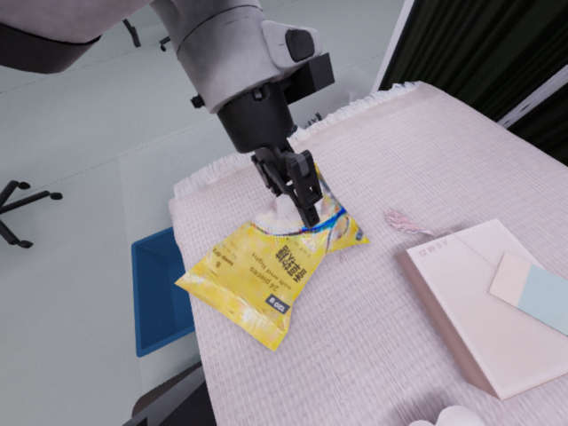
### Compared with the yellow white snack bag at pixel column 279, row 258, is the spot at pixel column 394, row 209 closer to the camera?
No.

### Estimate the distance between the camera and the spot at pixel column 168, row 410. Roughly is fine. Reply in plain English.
In this image, the depth of the spot at pixel column 168, row 410 is roughly 27 centimeters.

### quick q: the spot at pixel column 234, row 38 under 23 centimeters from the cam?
Yes.

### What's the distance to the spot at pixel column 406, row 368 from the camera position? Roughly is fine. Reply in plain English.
The scene depth at the spot at pixel column 406, row 368 is 23 centimeters.

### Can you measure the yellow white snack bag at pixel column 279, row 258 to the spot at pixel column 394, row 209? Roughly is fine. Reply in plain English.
The 3D distance between the yellow white snack bag at pixel column 279, row 258 and the spot at pixel column 394, row 209 comes to 24 centimeters.

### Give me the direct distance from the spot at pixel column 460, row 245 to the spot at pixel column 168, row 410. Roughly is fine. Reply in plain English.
The actual distance between the spot at pixel column 460, row 245 and the spot at pixel column 168, row 410 is close to 51 centimeters.

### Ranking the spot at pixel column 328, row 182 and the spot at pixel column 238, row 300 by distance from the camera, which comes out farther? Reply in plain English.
Checking the spot at pixel column 328, row 182 against the spot at pixel column 238, row 300, the farther from the camera turns out to be the spot at pixel column 328, row 182.

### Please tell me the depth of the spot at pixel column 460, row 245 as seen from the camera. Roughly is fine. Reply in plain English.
The distance from the camera to the spot at pixel column 460, row 245 comes out to 25 centimeters.

